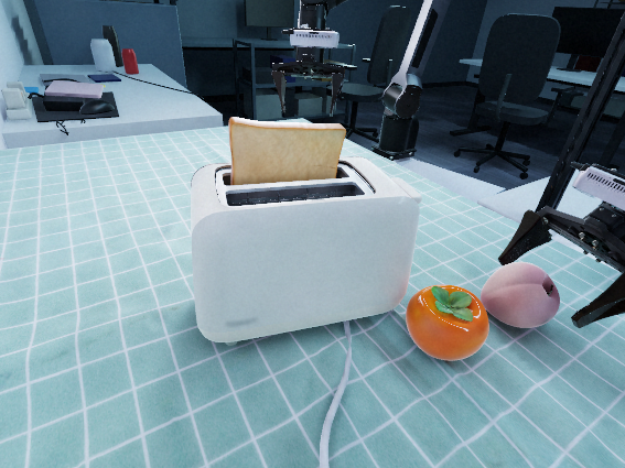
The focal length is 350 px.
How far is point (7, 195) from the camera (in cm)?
60.5
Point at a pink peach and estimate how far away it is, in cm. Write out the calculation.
Location: (537, 296)
Edges: (499, 319), (545, 273)
Size in the image = sqrt((545 - 499)**2 + (319 - 273)**2) = 65 px
Real size ~ 7.2 cm
Depth = focal length * real size / size in the image = 350 * 7.2 / 65 = 38.8 cm
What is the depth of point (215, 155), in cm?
81.1
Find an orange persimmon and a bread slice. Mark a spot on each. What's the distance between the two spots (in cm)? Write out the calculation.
Orange persimmon: pixel (458, 325), depth ~ 33.9 cm
Bread slice: pixel (268, 141), depth ~ 32.6 cm
Difference in the image plane ~ 25.2 cm
Depth difference = 33.9 - 32.6 = 1.3 cm
Total distance = sqrt(difference in the image plane**2 + depth difference**2) = sqrt(25.2**2 + 1.3**2) = 25.2 cm
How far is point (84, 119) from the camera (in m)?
1.065
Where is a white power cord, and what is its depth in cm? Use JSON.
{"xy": [330, 415], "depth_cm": 28.4}
